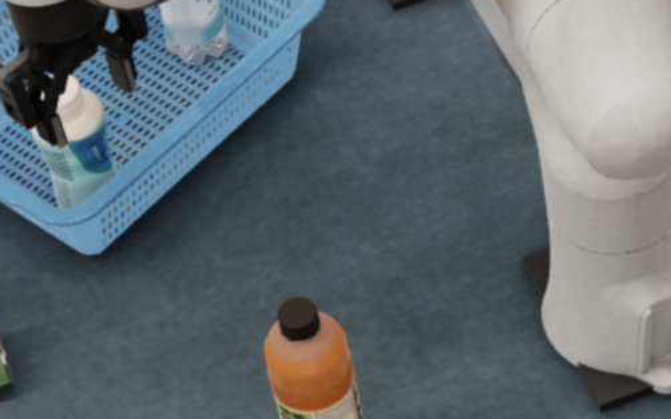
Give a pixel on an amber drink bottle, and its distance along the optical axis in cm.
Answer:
[330,406], 227.8 cm

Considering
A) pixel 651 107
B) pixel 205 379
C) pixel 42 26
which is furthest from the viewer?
pixel 205 379

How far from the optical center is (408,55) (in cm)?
268.3

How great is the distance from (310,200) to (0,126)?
310 millimetres

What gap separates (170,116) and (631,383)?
525mm

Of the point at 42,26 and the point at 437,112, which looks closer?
the point at 42,26

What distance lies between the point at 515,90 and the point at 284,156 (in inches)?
8.45

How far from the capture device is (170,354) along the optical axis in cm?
250.0

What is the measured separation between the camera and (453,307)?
8.165ft

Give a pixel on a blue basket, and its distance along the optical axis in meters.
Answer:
(150,168), 2.633 meters

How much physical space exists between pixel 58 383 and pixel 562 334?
0.43 m

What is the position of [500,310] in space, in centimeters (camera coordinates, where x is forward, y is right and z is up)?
(248.0, 13.8, -8.5)

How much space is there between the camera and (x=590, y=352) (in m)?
2.41

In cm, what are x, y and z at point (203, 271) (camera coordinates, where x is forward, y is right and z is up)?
(255.3, -11.4, -5.4)

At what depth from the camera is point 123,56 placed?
233.8 cm

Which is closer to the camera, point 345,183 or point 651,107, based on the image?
point 651,107

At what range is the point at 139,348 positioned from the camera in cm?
250.8

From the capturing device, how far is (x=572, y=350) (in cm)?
241.7

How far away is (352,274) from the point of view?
2.53 metres
